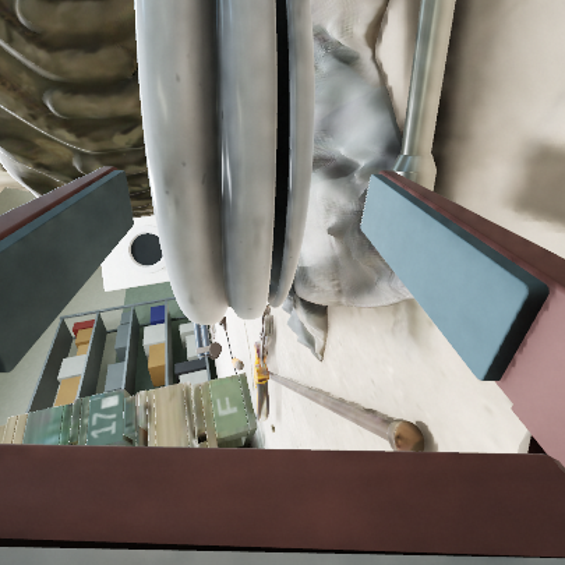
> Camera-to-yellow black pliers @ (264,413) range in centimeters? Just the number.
51.3
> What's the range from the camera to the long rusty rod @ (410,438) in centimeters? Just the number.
16.9
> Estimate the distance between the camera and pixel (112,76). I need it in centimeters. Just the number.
32.4
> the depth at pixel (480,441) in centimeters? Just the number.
13.9
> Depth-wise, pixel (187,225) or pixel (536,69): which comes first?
pixel (536,69)
